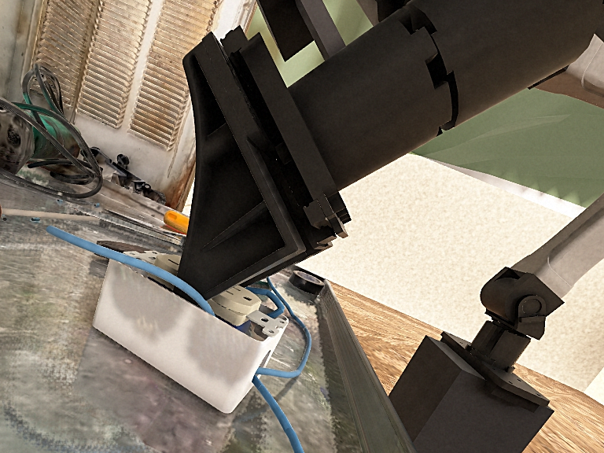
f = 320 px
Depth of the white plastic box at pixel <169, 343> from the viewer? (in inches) 6.1 inches
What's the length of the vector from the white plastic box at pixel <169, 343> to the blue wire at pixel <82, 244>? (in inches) 2.6 inches
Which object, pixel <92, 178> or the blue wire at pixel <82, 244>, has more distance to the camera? pixel <92, 178>
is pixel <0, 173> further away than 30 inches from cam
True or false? false
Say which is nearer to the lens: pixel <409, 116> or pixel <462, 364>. pixel <409, 116>
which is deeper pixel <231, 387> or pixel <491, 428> pixel <491, 428>
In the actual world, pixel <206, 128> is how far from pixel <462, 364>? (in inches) 21.3 inches
